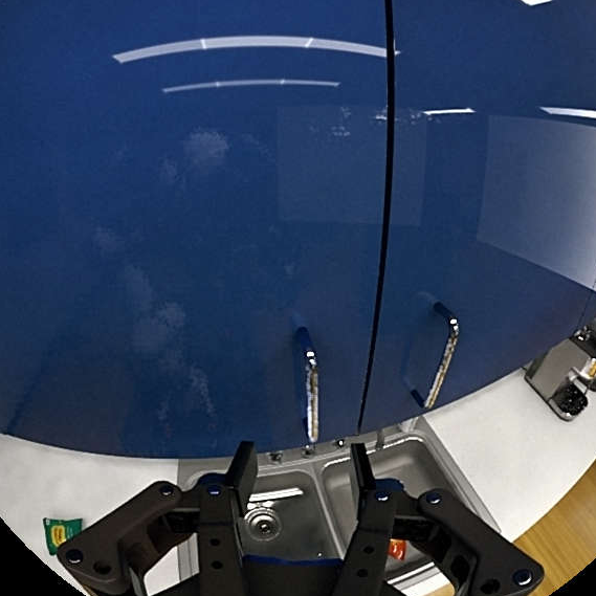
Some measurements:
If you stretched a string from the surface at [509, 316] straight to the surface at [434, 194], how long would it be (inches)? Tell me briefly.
Estimated: 7.3 inches.
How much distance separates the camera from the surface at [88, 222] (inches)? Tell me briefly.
4.9 inches from the camera.
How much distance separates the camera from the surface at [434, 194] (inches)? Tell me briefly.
It's 6.1 inches away.
